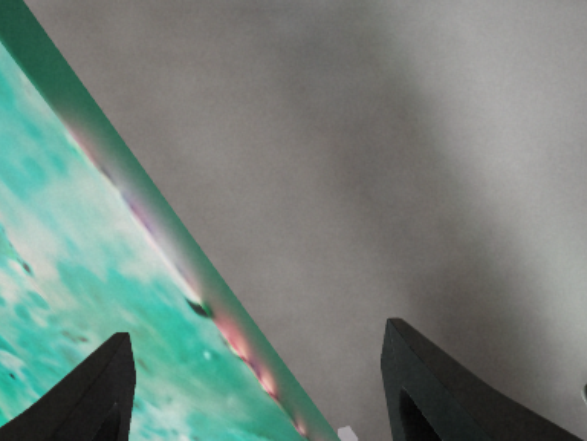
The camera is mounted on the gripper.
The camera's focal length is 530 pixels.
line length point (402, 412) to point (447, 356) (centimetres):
1.9
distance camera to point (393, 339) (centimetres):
10.9
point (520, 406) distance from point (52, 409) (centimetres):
6.8
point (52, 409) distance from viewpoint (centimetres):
7.8
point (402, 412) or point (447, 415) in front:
point (447, 415)
